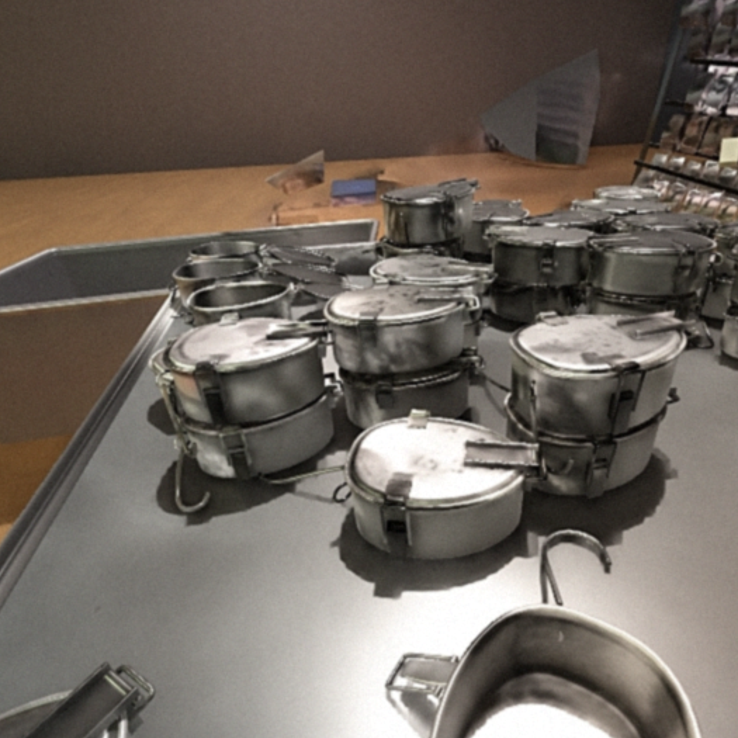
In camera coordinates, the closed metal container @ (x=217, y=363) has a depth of 457 mm.
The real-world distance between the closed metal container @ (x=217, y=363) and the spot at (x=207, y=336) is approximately 67 mm.
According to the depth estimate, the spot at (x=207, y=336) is 512 mm from the camera.
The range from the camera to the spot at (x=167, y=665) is 344 mm.
